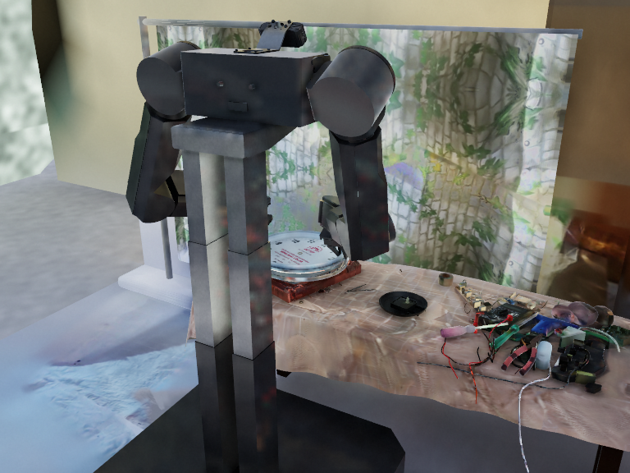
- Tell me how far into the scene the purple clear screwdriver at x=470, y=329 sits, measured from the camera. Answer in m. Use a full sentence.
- From where the picture was taken, the purple clear screwdriver at x=470, y=329 is about 1.42 metres away.
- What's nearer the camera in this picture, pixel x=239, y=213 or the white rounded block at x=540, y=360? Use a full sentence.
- Of the two, pixel x=239, y=213 and the white rounded block at x=540, y=360, the one nearest the camera is pixel x=239, y=213.
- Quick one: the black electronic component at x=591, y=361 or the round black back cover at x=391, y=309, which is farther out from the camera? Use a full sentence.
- Of the round black back cover at x=391, y=309 and the black electronic component at x=591, y=361, the camera is farther from the round black back cover.
